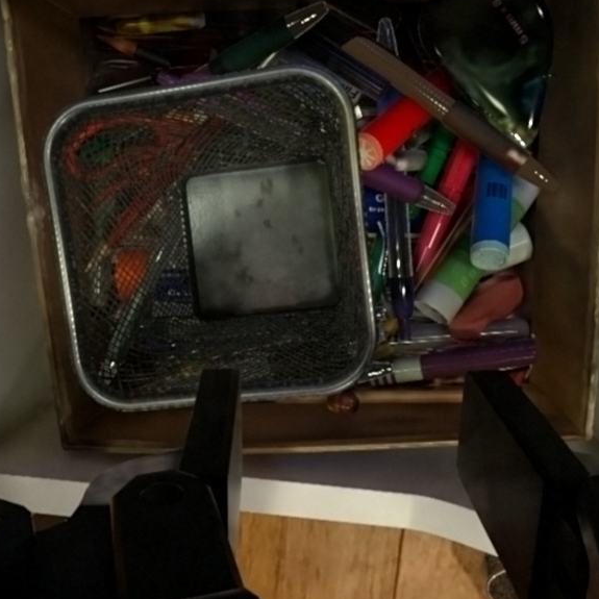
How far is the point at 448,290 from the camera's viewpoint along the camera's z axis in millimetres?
310

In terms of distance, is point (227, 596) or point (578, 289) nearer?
point (227, 596)

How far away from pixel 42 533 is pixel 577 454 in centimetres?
7.3

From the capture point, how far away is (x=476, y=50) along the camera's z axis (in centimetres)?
29.7

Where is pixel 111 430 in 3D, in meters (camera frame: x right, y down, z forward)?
(-0.088, 0.062, 0.315)

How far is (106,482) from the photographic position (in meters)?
0.089

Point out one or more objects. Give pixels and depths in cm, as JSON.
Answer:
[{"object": "brown pen", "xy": [440, 102], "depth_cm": 29.8}, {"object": "tape roller", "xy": [493, 71], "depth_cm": 29.8}, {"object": "black mesh pen holder", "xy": [264, 219], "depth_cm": 31.5}, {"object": "transparent pen", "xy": [398, 218], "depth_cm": 31.1}, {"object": "blue glue stick", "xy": [489, 198], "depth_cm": 30.0}]

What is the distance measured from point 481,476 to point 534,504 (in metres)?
0.023

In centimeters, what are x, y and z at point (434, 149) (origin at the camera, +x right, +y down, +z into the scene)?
(6.2, -6.8, 31.9)

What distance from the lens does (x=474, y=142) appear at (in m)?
0.297

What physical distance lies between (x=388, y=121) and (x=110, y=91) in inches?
5.22

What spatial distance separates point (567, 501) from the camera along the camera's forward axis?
0.286 feet

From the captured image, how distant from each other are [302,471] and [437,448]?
0.255 feet

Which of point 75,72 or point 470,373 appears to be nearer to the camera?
point 470,373

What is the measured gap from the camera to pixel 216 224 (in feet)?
1.042

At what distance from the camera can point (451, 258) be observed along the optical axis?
315 mm

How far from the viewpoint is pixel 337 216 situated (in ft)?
0.956

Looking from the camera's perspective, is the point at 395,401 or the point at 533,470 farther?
the point at 395,401
